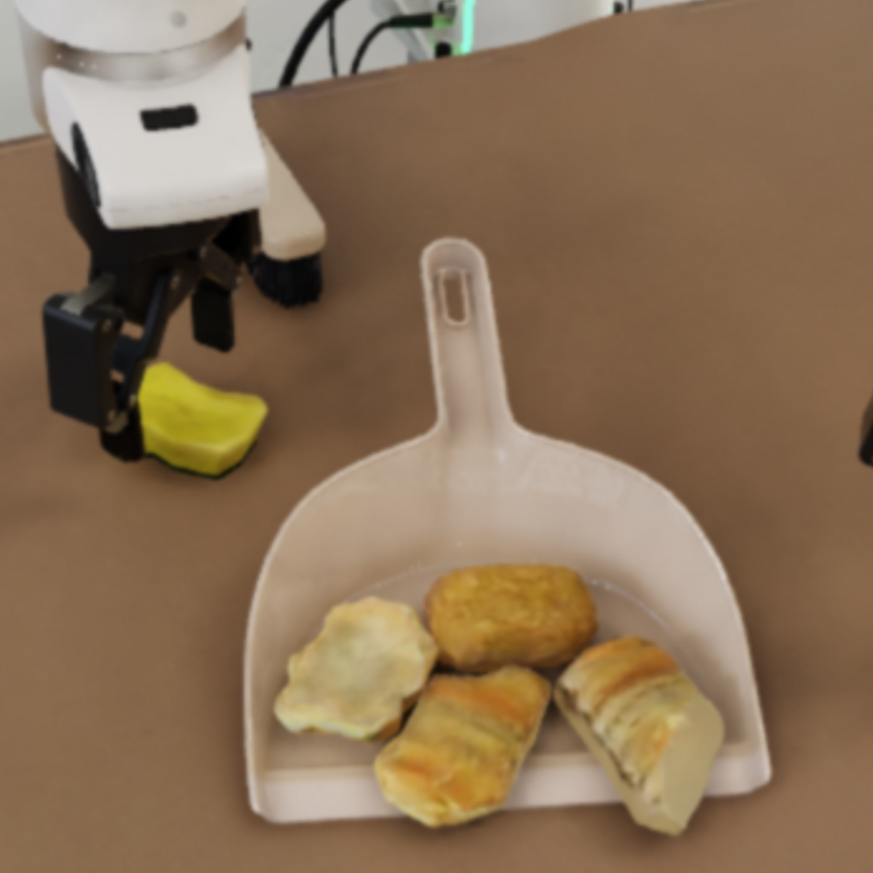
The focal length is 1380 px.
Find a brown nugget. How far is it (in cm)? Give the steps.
Position in the image: (491, 635)
Edge pixels: (422, 617), (598, 617)
Span in pixels = 598 − 422 = 176 px
Real span ≈ 8.0 cm
Depth = focal length × real span ÷ span in pixels = 1380 × 8.0 ÷ 176 = 62.7 cm
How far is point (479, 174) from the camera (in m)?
0.90
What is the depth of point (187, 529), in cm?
68.8
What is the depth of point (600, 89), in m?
0.97
